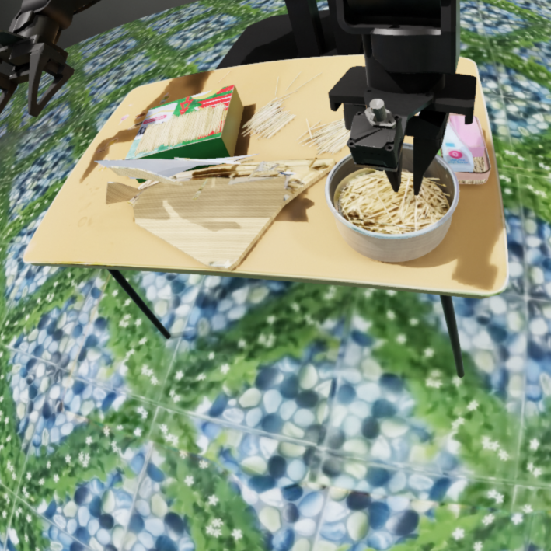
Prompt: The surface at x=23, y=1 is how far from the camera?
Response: 38.3 centimetres

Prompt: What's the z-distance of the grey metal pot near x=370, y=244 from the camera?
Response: 32.0 centimetres

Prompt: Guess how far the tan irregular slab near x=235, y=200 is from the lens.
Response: 42.3 centimetres

